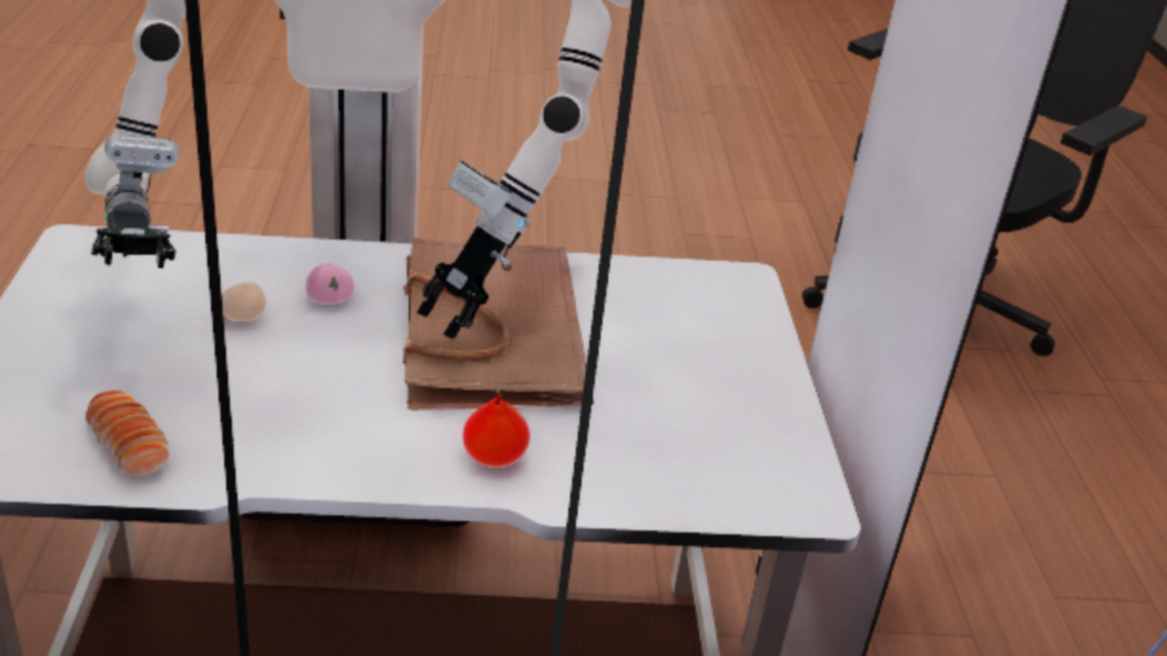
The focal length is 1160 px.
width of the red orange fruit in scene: 0.08 m.
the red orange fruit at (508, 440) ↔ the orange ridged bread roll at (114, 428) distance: 0.49 m.
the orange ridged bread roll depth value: 1.46 m.
